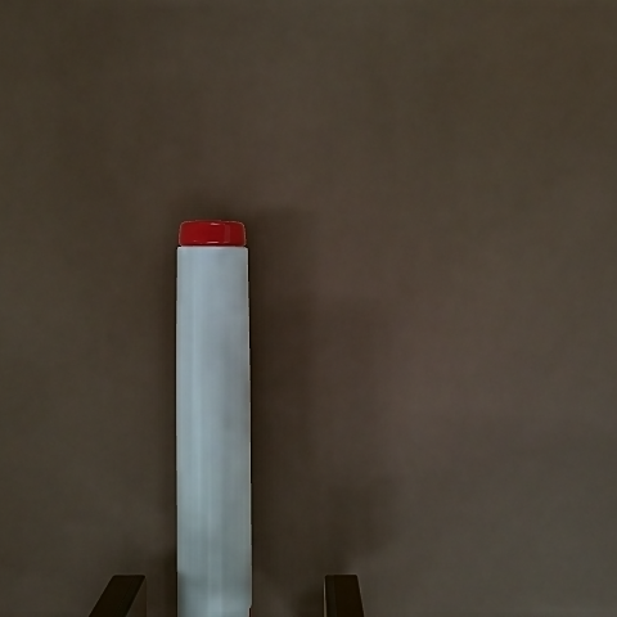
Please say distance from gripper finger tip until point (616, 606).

8.6 centimeters.

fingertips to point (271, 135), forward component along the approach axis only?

0.5 centimeters.

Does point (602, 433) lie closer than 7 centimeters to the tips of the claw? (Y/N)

N.

